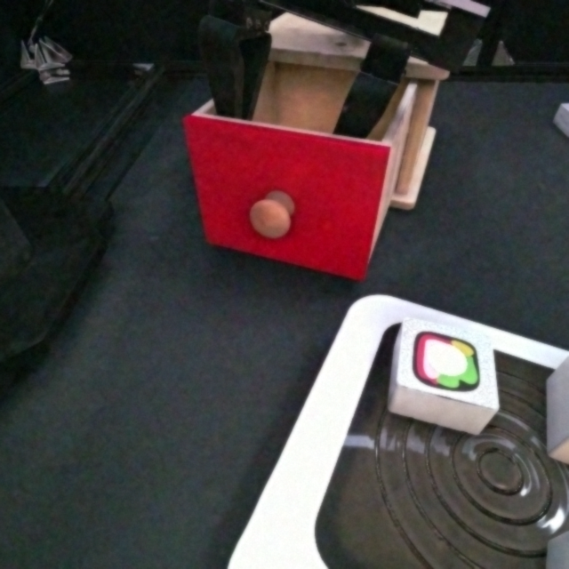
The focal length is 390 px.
[request] How far does point (272,319) lie from the point of view of this shot (inches)? Answer in JSON.
[reply] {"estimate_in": 9.6}
[request] If I'm looking through this camera, how far away is point (350,488) (inches)? Answer in JSON.
[reply] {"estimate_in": 5.6}
[request] Compare point (464,155) with the white block seen at (431,364): which one is closer to the camera? Answer in JSON.
[reply] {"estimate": "white block seen at (431,364)"}
[request] For this photo, is point (359,86) or point (251,348) closer to the camera? Answer in JSON.
[reply] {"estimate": "point (359,86)"}
